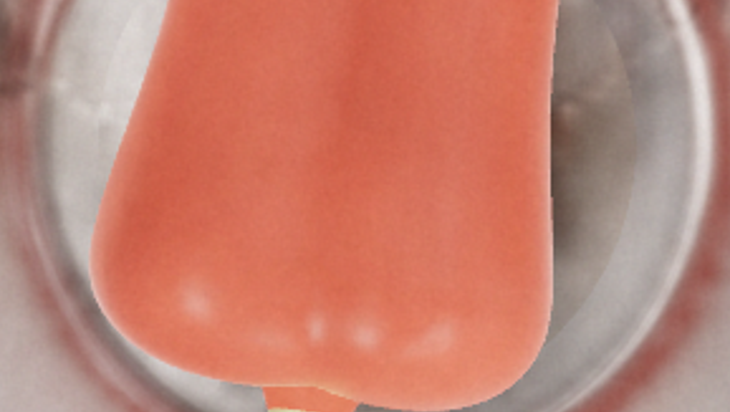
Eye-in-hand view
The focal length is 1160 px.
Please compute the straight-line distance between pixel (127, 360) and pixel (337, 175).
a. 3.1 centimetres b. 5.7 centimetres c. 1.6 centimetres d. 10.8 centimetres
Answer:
b
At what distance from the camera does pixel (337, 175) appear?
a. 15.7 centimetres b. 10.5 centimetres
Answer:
b
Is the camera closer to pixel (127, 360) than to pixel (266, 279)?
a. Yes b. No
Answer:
b
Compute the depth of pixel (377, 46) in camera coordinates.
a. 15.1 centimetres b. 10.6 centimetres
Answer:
b
